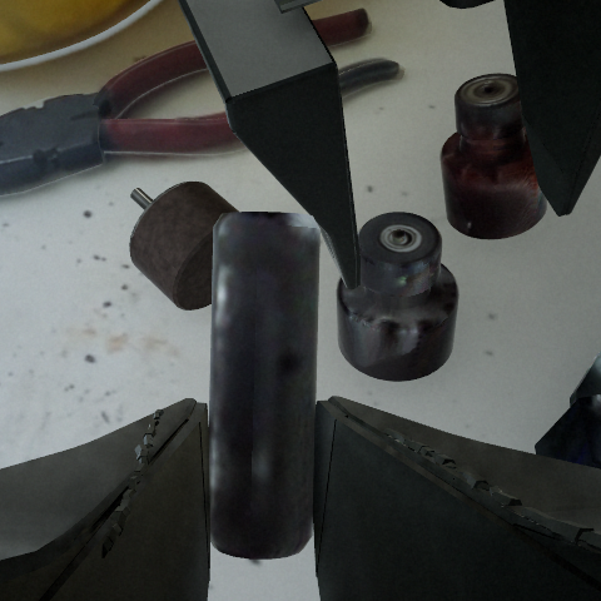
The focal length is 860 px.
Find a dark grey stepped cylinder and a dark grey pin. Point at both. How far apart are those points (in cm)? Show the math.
Dark grey stepped cylinder: at (395, 327), depth: about 24.9 cm
Dark grey pin: at (268, 269), depth: about 9.1 cm
Gap in the image plane: about 4.3 cm
Depth gap = 24.9 - 9.1 = 15.8 cm
Distance = sqrt(gap in the image plane^2 + depth gap^2) = sqrt(4.3^2 + 15.8^2) = 16.4 cm
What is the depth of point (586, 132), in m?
0.193
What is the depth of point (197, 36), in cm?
15.9
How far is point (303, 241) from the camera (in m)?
0.092
